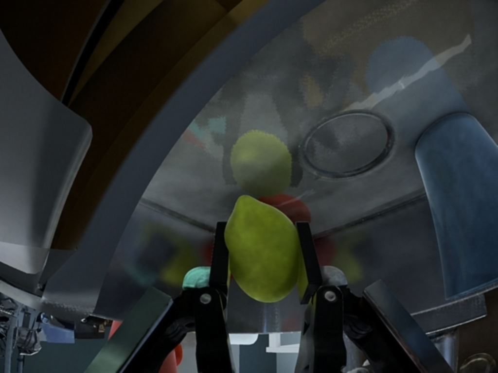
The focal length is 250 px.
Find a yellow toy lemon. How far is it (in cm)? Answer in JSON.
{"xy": [252, 243], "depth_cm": 10.0}
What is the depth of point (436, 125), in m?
0.080
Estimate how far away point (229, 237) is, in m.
0.106
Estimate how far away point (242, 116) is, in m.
0.085
